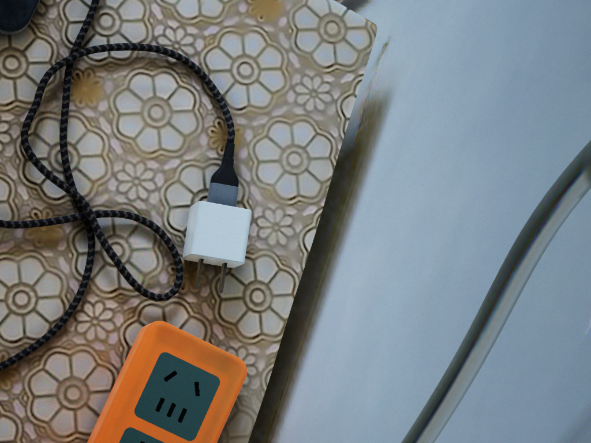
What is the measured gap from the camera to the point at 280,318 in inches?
36.18

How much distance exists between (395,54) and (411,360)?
0.300 meters

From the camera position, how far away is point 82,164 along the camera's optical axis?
89.9cm

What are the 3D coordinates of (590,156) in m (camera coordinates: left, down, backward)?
(-0.085, -0.019, -0.490)

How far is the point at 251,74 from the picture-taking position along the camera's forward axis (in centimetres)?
92.9

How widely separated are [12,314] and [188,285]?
0.307 ft

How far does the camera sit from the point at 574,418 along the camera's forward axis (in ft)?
1.840

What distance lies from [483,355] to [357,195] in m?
0.425

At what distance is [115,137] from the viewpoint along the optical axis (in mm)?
905

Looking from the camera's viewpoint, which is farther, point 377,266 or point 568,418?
point 377,266

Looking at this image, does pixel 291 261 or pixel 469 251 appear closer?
pixel 469 251

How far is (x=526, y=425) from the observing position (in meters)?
0.598

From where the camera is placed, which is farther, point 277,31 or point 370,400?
point 277,31

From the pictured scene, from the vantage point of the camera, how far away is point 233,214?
2.912 ft

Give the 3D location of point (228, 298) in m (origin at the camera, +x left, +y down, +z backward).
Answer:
(0.036, 0.041, -0.911)

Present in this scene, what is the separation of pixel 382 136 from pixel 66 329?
0.210 meters

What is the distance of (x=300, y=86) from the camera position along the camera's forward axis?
938 millimetres
